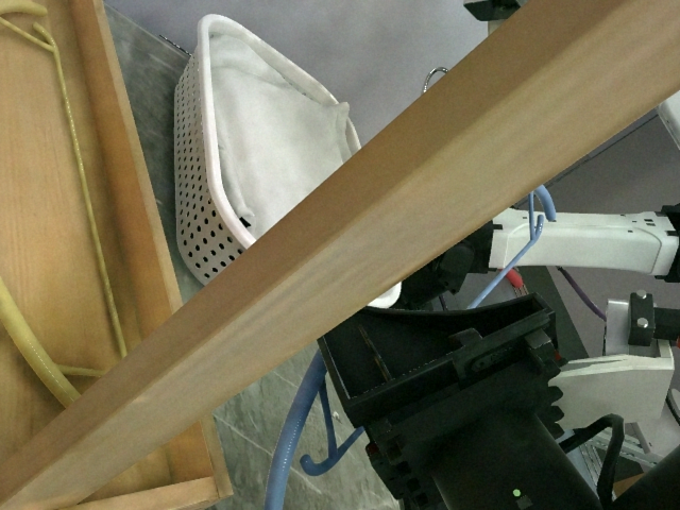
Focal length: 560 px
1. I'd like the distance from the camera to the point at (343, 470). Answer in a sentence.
Its depth is about 19.8 in.
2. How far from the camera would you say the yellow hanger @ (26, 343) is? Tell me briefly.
Maybe 12.7 in.
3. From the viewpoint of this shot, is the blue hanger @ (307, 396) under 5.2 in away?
No.
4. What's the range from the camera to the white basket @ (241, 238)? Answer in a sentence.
That's 16.9 in.
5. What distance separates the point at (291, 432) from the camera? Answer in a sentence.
That's 11.3 in.
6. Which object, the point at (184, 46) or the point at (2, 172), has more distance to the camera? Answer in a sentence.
The point at (184, 46) is deeper.
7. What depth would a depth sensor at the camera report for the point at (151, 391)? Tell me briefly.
7.1 in.
